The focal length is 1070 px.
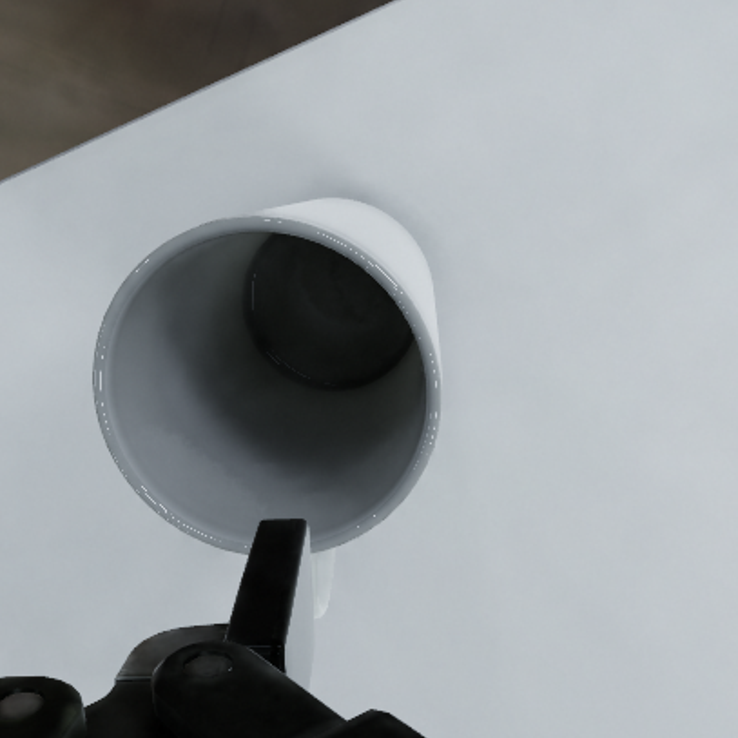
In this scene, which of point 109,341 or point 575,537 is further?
point 575,537

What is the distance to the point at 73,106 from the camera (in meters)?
1.105

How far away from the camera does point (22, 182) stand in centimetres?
38.1

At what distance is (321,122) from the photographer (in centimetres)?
36.4

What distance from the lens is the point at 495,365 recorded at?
0.379 meters

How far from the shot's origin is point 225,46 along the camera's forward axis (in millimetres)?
1075

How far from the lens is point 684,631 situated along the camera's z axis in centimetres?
39.7

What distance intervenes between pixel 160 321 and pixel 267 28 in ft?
2.763

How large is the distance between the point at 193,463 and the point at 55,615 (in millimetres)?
172

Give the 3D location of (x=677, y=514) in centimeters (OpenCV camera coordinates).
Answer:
(11.2, 5.3, 38.6)

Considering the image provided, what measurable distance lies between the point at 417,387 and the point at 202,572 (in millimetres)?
155

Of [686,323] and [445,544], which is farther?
[445,544]

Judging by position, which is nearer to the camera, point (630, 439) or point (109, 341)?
point (109, 341)

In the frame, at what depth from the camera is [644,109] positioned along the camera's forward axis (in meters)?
0.352

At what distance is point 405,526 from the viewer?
399 millimetres

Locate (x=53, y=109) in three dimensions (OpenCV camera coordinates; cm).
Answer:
(-32.2, -26.4, 110.8)

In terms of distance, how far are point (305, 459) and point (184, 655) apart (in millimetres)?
203
